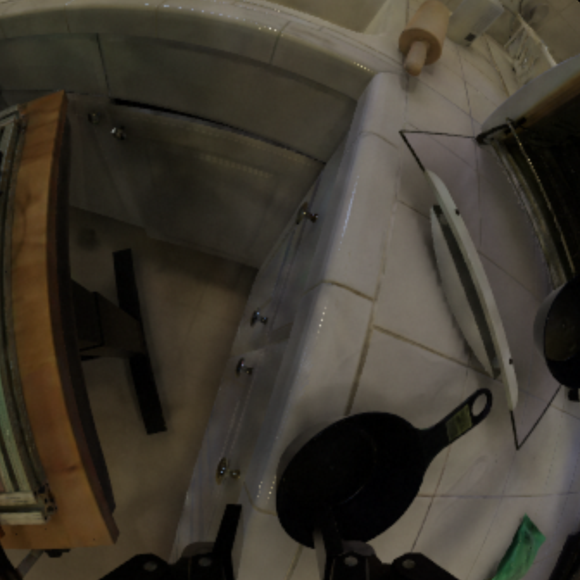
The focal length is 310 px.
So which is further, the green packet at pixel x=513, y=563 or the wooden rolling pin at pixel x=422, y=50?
The wooden rolling pin.
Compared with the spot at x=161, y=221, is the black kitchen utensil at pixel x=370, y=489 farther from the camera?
No.
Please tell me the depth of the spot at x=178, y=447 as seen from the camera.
~92.5 cm.
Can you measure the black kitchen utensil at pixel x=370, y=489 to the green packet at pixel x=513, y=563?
~25.7 cm.
